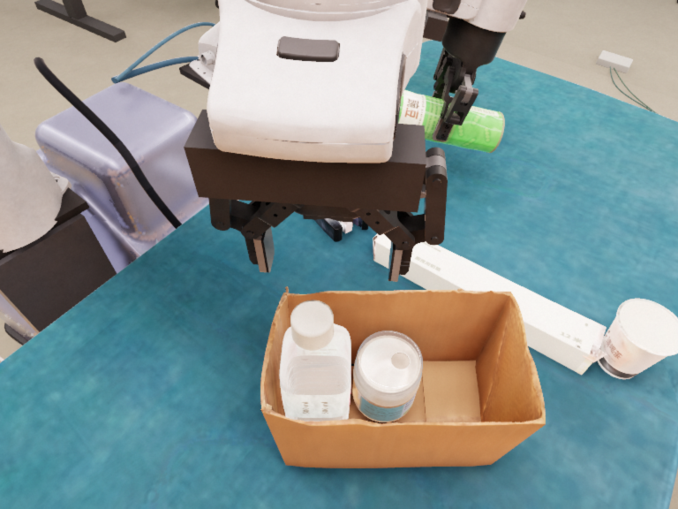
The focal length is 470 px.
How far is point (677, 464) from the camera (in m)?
0.527
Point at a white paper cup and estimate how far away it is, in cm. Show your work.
Pixel: (652, 326)
Opposite edges: (619, 305), (652, 365)
Apparent size = √((652 − 619)² + (365 − 305)²) = 68 px
Physical size ≈ 7.6 cm
Distance = focal length × physical size ÷ apparent size = 470 × 7.6 ÷ 68 = 52.5 cm
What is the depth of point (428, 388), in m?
0.555
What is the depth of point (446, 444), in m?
0.434
